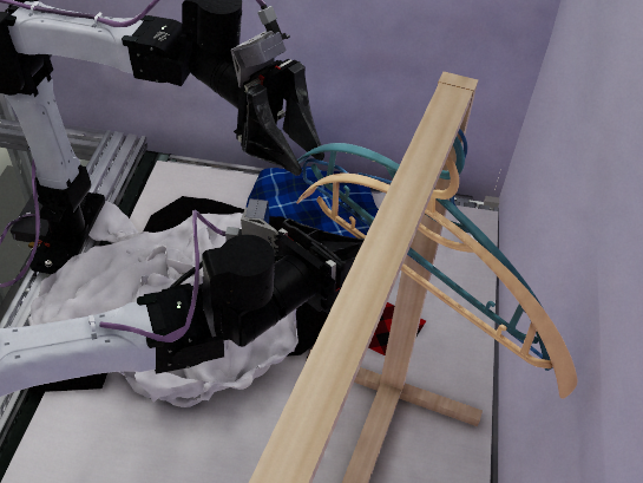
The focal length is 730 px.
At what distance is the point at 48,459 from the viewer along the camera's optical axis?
1.079m

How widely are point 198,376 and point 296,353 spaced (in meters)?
0.175

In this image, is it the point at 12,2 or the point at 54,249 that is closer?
the point at 12,2

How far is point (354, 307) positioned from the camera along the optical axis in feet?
1.793

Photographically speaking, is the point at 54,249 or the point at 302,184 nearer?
the point at 54,249

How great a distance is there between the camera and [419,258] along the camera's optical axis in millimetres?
867

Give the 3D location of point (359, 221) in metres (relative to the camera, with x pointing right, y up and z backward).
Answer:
(0.070, 0.037, -1.366)

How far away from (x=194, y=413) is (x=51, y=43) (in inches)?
22.99

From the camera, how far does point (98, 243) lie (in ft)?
4.513

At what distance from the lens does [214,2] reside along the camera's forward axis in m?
0.901

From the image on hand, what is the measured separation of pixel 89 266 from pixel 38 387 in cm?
21.5

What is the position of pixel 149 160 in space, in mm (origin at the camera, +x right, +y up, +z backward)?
(-361, 171, -1534)

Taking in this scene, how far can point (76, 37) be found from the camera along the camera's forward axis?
0.978m

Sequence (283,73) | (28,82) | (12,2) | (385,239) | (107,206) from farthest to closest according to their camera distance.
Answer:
(107,206), (28,82), (12,2), (283,73), (385,239)

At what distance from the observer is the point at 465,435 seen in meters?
1.137

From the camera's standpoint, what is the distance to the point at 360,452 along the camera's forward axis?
3.542ft

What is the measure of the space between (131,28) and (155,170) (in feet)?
1.836
